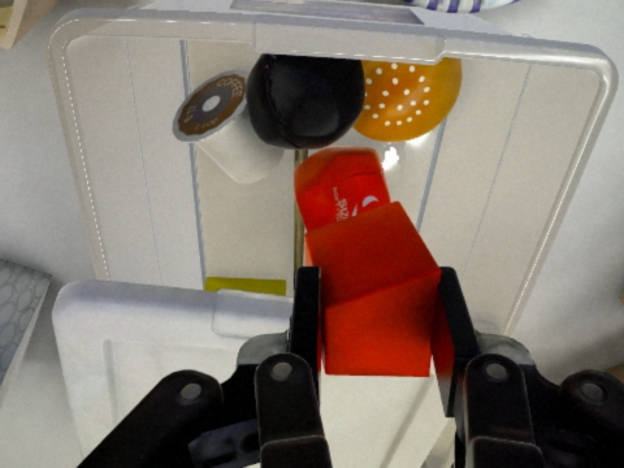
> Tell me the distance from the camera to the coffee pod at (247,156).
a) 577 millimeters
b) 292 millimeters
b) 292 millimeters
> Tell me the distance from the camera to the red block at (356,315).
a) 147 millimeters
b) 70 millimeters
a) 147 millimeters
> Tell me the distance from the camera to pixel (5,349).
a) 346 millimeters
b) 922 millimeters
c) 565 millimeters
a) 346 millimeters
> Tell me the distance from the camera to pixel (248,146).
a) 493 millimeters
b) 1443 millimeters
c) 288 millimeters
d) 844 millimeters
c) 288 millimeters
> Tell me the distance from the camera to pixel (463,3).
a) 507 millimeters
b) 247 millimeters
b) 247 millimeters
